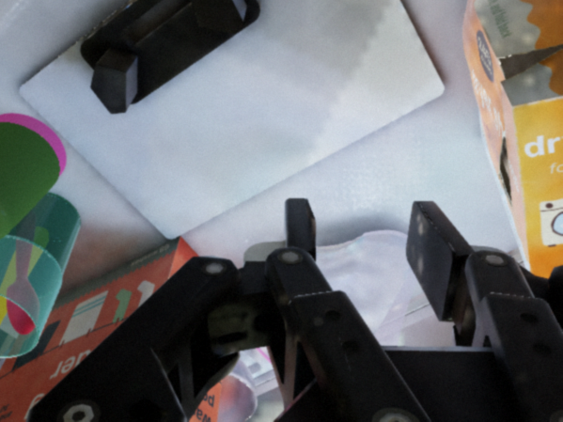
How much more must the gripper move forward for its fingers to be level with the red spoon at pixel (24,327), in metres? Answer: About 0.170 metres
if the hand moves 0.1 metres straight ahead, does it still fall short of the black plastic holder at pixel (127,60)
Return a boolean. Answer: True
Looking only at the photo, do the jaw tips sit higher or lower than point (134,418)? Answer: Higher
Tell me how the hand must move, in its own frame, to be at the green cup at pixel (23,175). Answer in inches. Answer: Left by 8.9 inches; down by 2.6 inches; forward by 9.1 inches
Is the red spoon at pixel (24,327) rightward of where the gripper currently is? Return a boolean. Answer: False
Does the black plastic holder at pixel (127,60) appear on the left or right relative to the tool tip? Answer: Left
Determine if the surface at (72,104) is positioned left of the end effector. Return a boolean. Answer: True
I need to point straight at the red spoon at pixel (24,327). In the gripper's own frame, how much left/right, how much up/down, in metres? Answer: Left by 0.216 metres; down by 0.169 metres
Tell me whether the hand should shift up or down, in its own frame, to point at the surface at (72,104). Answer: Down
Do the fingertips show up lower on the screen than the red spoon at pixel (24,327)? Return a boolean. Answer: False
